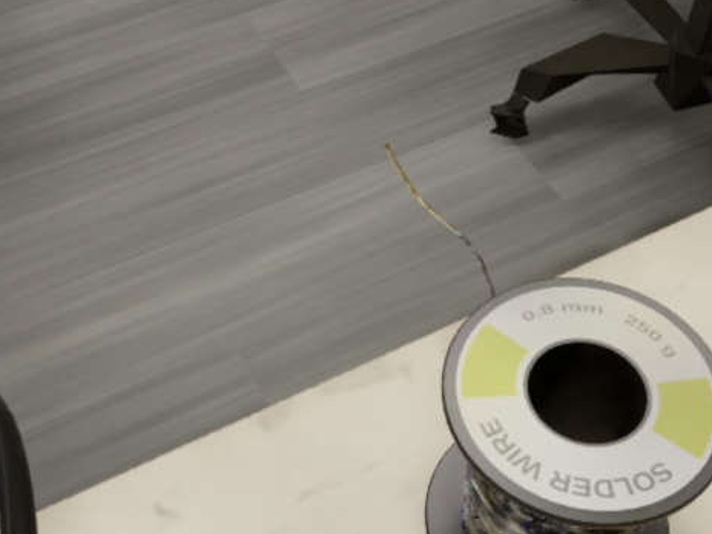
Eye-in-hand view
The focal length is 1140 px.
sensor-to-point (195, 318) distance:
4.7 ft
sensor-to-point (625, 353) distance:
0.7 ft
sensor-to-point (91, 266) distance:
4.8 ft
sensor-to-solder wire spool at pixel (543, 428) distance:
0.7 ft
